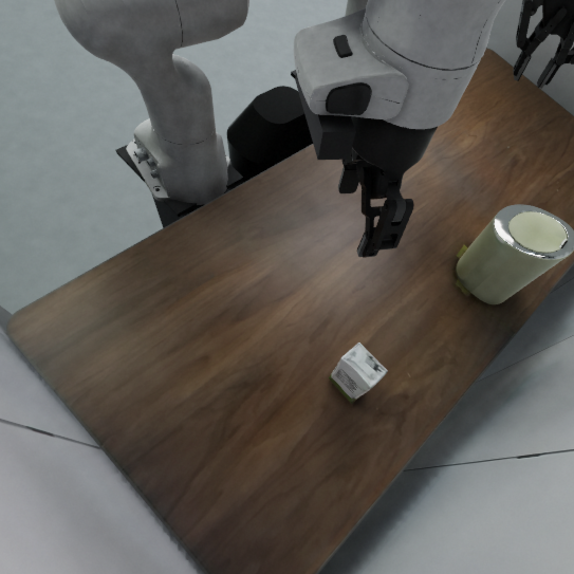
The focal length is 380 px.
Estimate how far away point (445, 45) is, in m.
0.241
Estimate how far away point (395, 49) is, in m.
0.248
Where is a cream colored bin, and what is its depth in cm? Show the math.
Position in the image: (495, 271)
Edge pixels: (491, 220), (533, 279)
Apparent size = sqrt((533 - 491)**2 + (279 - 220)**2) = 72 px
True size ~ 13.1 cm
Distance = focal length * true size / apparent size = 380 * 13.1 / 72 = 69.1 cm
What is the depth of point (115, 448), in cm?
54.3
